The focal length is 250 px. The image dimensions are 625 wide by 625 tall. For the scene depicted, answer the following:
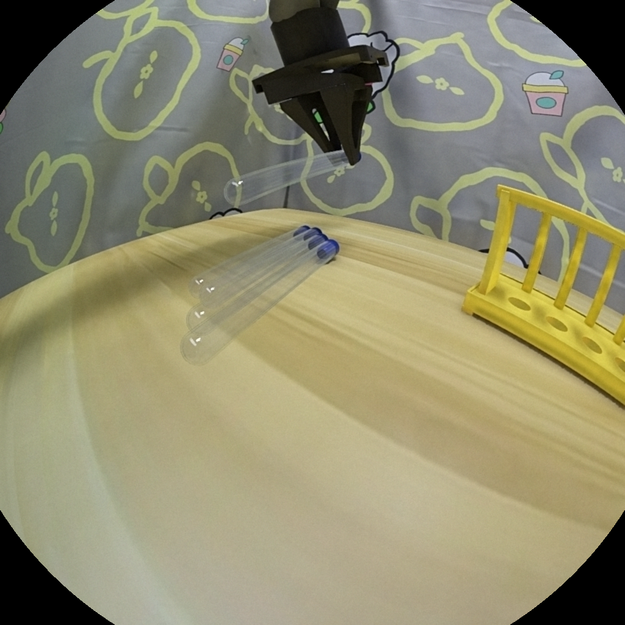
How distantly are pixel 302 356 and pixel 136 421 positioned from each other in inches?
2.94

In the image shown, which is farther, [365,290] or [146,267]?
[146,267]

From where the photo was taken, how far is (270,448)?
2.82 inches

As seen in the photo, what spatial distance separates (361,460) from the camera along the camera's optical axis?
0.068 metres

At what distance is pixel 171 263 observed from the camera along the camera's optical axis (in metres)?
0.213

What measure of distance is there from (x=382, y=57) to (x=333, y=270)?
0.187m

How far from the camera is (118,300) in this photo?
15.1cm

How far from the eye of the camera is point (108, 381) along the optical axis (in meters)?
0.087

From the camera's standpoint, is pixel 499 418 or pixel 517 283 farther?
pixel 517 283

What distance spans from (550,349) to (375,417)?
0.119m

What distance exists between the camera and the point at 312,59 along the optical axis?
0.381ft

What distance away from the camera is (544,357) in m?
0.105

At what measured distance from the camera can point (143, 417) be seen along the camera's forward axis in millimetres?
75

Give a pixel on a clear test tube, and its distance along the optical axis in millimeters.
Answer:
[263,185], 123 millimeters

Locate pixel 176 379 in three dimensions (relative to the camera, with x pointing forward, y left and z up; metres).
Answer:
(0.094, 0.057, -0.028)

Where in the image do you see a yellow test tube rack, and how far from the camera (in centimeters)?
(546,329), 10.7 centimeters

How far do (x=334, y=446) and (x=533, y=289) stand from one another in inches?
8.17

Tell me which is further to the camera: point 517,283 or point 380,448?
point 517,283

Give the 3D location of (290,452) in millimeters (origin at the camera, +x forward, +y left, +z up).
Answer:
(71, 7, -43)
